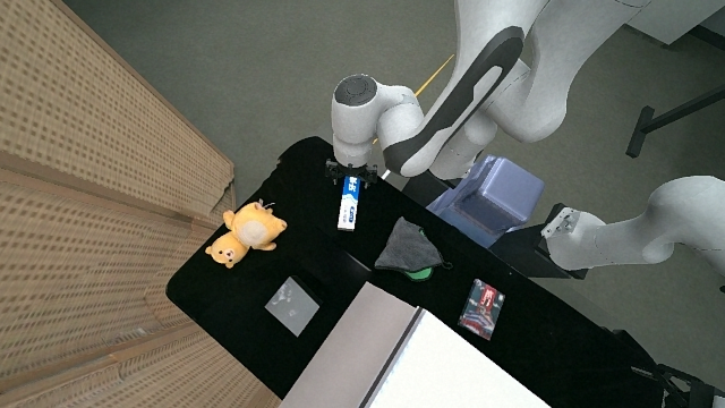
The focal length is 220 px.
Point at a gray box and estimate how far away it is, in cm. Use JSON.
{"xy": [286, 304], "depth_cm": 57.6}
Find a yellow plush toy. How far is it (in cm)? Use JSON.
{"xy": [259, 226], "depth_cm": 62.0}
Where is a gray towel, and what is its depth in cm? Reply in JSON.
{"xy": [412, 241], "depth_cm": 71.0}
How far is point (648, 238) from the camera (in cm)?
49.6
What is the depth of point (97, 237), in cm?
65.5
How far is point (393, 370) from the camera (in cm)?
13.1
